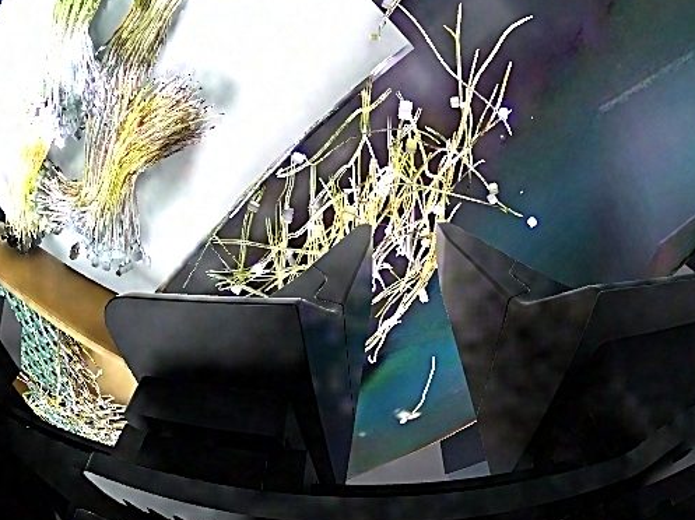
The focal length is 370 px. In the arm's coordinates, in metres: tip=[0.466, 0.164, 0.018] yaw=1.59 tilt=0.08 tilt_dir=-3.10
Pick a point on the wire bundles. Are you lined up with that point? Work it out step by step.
Wire bundles: pixel (155, 122)
Where the gripper would land: (391, 178)
Offset right in the picture ≈ -0.114 m
Offset up in the picture ≈ 0.037 m
Picture right, in the arm's axes = (cos(yaw), sin(yaw)) = (cos(1.59), sin(1.59)) = (-0.019, 1.000)
Picture up, in the arm's axes = (-sin(yaw), cos(yaw)) = (-1.000, -0.019)
Move = offset right · picture right + offset up · picture up = -0.114 · (-0.019, 1.000) + 0.037 · (-1.000, -0.019) = (-0.035, -0.115) m
Goal = tip + move = (0.466, 0.164) + (-0.035, -0.115) = (0.431, 0.049) m
Length of the move = √((-0.035)² + (-0.115)²) = 0.120 m
Lined up (within 0.02 m)? 0.120 ≥ 0.02, so no
